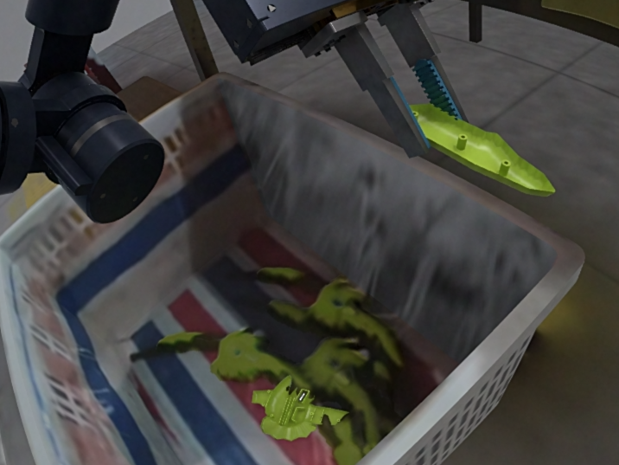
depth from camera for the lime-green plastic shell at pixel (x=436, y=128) About 266mm.
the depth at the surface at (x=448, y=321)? About 696mm.
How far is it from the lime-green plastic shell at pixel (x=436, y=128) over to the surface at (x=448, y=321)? About 505mm.
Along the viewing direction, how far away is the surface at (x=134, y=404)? About 809mm.
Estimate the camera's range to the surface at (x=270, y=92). About 784mm.
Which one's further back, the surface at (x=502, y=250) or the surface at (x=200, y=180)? The surface at (x=200, y=180).
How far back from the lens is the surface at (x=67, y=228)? About 834mm.
